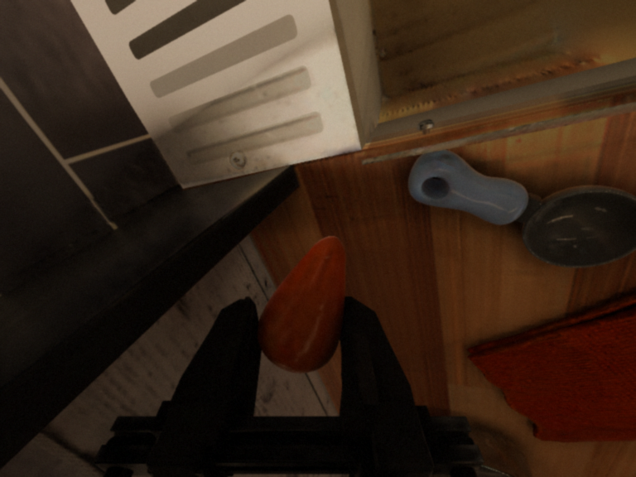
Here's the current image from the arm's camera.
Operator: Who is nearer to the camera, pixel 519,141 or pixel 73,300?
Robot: pixel 73,300
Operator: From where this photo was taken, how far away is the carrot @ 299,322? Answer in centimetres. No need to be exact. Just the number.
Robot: 9
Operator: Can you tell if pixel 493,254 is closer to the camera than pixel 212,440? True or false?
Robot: false
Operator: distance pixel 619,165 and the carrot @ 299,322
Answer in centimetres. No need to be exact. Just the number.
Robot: 13
